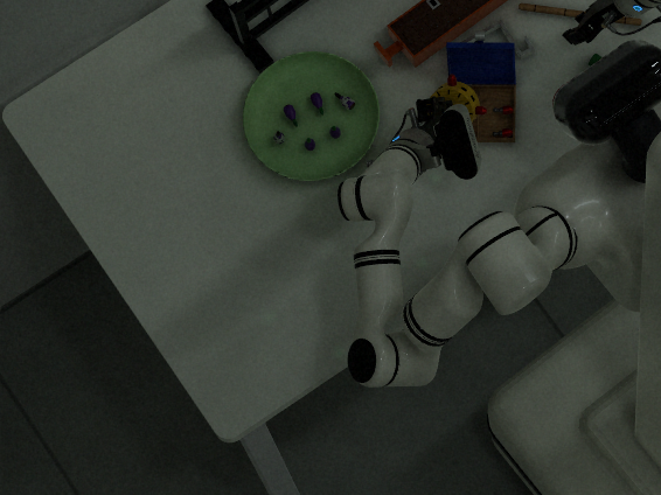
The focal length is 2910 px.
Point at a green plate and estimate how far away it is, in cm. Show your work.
Position in the image: (282, 82)
Edges: (242, 116), (379, 116)
Apparent size = 379 - 242 = 137 px
Actual size ~ 19.5 cm
Distance = focal length * actual size / apparent size = 2910 * 19.5 / 137 = 414.2 cm
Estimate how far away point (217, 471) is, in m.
4.777
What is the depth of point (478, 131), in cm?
416.9
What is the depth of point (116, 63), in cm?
421.5
